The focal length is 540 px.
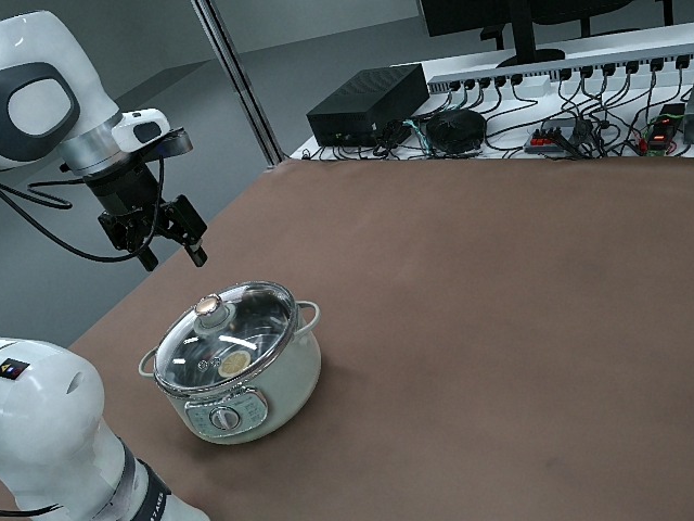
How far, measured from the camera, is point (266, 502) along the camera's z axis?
0.728 m

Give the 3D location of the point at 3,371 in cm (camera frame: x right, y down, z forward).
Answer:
(-28.0, 9.1, 42.8)

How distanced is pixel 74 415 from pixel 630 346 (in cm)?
67.7

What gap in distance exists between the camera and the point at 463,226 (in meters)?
1.079

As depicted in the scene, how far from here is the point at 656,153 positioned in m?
1.057

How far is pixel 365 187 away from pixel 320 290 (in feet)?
1.245

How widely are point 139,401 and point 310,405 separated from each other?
358 millimetres

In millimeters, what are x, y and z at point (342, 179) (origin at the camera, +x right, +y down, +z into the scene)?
(-14, -213, 1420)

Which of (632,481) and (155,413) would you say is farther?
(155,413)

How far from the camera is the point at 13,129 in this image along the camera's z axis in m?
0.505

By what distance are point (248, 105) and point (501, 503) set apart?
1221mm

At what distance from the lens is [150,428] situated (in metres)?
0.914

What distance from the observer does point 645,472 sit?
60.8 cm

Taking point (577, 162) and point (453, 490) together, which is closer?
point (453, 490)

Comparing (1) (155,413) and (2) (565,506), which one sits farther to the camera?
(1) (155,413)

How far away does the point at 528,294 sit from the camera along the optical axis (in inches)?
34.48

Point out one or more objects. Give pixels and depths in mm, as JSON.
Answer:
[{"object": "electric pot", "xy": [205, 416], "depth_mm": 753}, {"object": "clear glass pot lid", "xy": [257, 331], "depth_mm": 779}]

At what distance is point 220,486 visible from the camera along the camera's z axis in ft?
2.530
